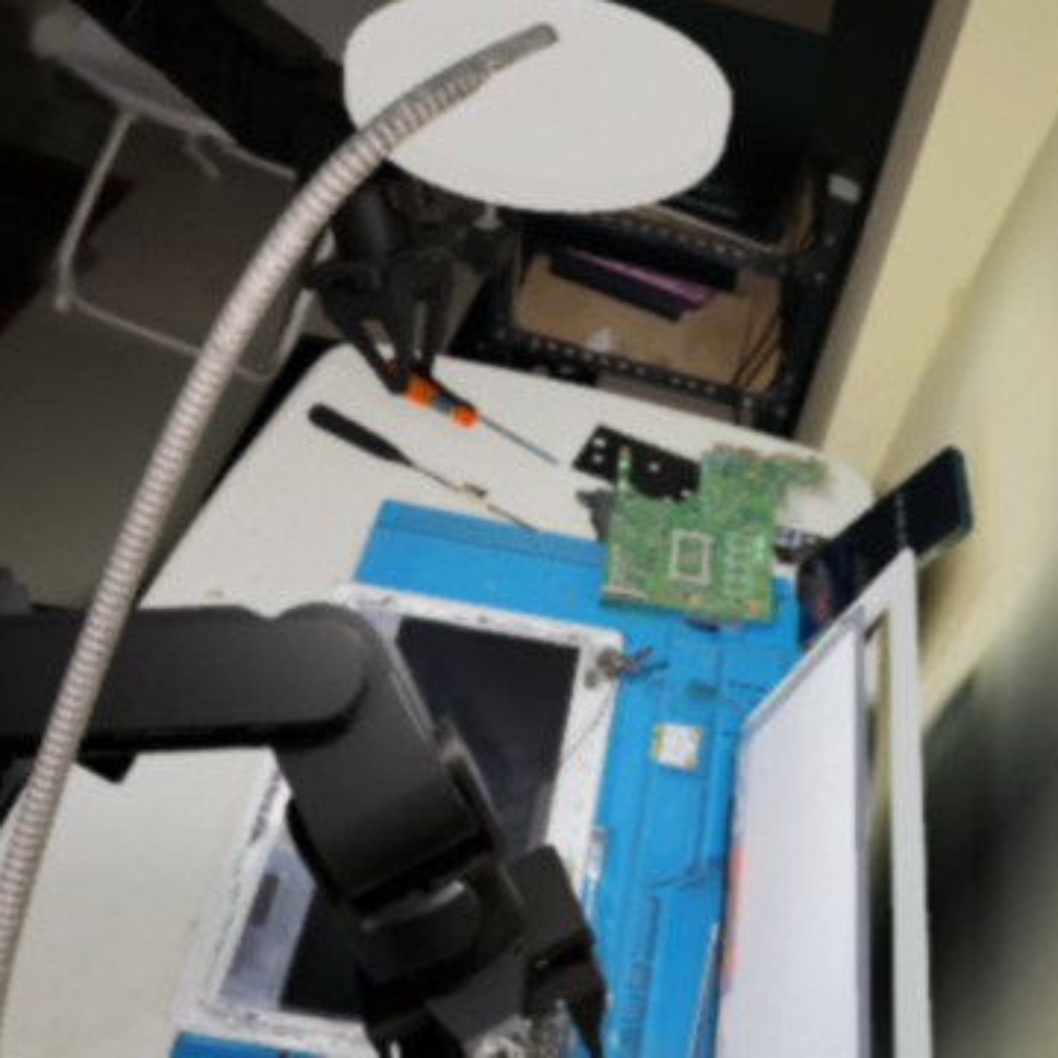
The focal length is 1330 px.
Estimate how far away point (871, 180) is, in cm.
158.8
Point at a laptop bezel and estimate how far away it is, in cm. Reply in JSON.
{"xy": [906, 974], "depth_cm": 56.2}
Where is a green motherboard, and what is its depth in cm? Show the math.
Position in the image: (703, 568)
Edge pixels: (608, 521), (772, 545)
Size in the image = √((772 - 608)² + (545 - 521)²) = 166 px
True size ≈ 11.7 cm
Distance from the camera = focal length × true size / size in the image = 1330 × 11.7 / 166 = 93.7 cm
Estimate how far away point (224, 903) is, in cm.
72.4
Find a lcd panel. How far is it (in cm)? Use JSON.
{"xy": [777, 812], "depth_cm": 74.2}
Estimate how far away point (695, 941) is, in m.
0.753
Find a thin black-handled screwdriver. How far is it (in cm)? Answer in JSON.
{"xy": [345, 433], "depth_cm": 98.1}
